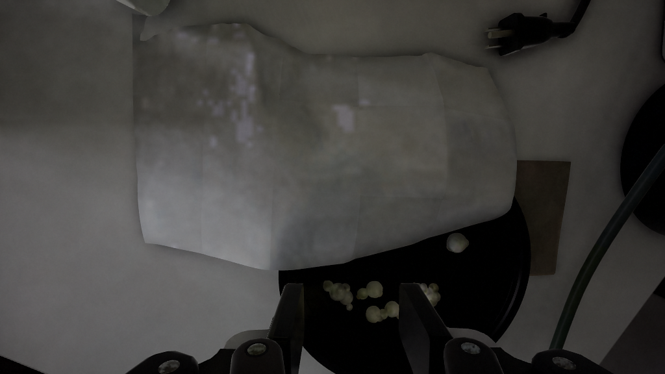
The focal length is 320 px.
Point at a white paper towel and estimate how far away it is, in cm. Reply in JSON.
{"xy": [467, 158], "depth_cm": 20.5}
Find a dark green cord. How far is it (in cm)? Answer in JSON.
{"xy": [580, 285], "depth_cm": 26.1}
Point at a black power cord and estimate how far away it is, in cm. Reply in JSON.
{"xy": [512, 30], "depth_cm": 23.8}
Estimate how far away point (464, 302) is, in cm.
26.3
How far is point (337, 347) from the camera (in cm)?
23.8
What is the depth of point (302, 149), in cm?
20.6
